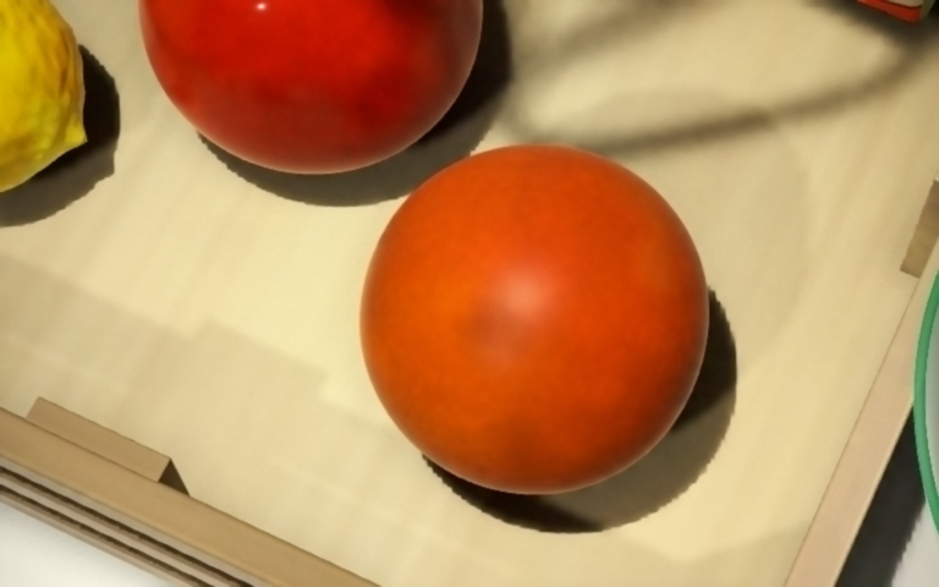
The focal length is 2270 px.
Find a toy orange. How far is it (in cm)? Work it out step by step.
Location: (574, 377)
Endpoints: (359, 319), (708, 319)
Span in the image = 708 - 359 = 349 px
True span ≈ 7.0 cm
Depth = focal length · true span / span in the image = 2270 · 7.0 / 349 = 45.5 cm
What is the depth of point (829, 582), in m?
0.434
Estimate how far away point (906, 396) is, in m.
0.447
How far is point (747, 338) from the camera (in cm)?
50.4
